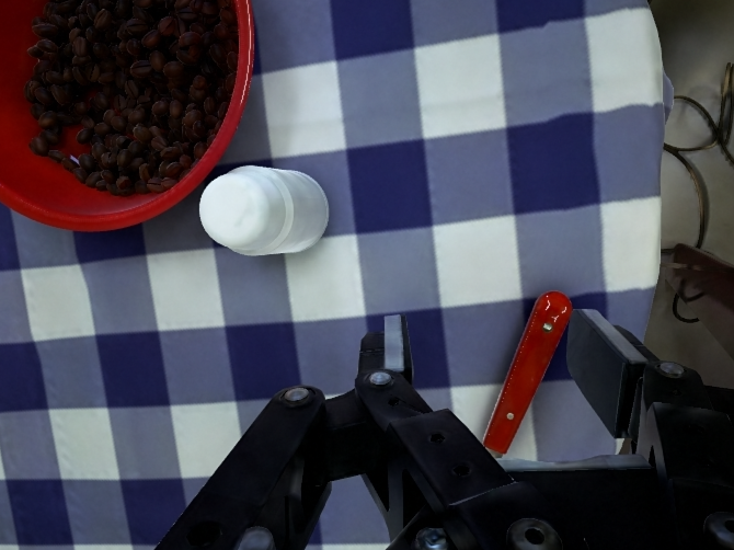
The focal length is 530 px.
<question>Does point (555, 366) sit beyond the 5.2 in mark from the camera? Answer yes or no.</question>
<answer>yes</answer>
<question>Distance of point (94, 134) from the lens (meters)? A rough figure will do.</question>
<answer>It's about 0.29 m away.</answer>
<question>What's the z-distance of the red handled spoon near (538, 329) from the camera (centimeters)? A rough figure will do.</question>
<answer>Looks like 26 cm.</answer>
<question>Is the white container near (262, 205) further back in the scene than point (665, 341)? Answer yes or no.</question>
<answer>no</answer>
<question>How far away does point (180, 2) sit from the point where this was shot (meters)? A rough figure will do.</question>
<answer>It's about 0.26 m away.</answer>
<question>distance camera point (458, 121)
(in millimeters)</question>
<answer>264 mm, roughly.</answer>
